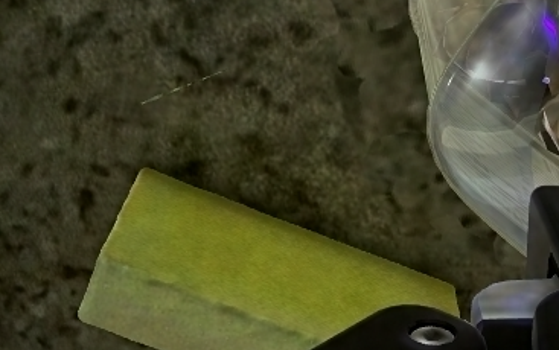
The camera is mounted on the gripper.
Does the spot at pixel (x=17, y=101) sit beyond the 0.7 m mark from the camera? -> No
Find the depth of the spot at pixel (x=297, y=52). -> 0.348 m
The spot at pixel (x=121, y=145) nearer to the lens than the spot at pixel (x=399, y=318)? -> No
Which is nearest the camera out of the spot at pixel (x=553, y=343) and the spot at pixel (x=300, y=117)? -> The spot at pixel (x=553, y=343)
What is the depth value of the spot at pixel (x=238, y=344)? -> 0.313 m
